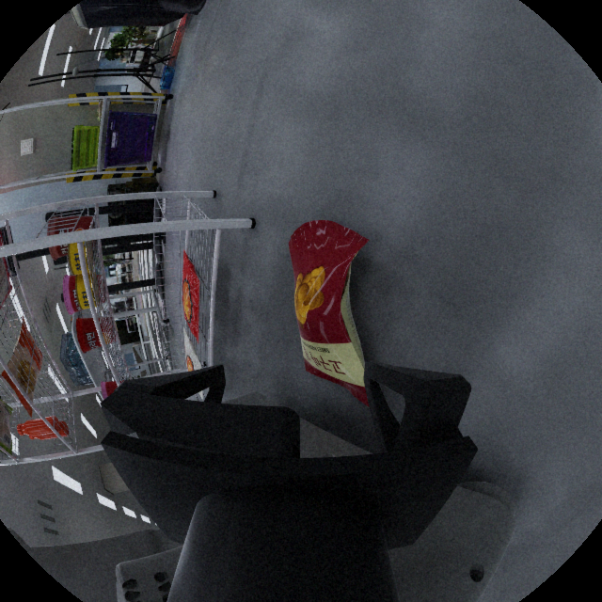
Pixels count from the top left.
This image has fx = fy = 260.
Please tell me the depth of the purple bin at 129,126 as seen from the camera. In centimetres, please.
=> 100.5cm.
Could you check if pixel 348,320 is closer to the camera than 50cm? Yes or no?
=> Yes.
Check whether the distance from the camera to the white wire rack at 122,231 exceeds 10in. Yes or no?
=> Yes.
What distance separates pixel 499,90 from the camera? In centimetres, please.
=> 12.1cm.
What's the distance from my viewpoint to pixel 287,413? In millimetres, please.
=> 71mm.
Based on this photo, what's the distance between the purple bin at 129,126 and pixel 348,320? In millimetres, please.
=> 1644mm.
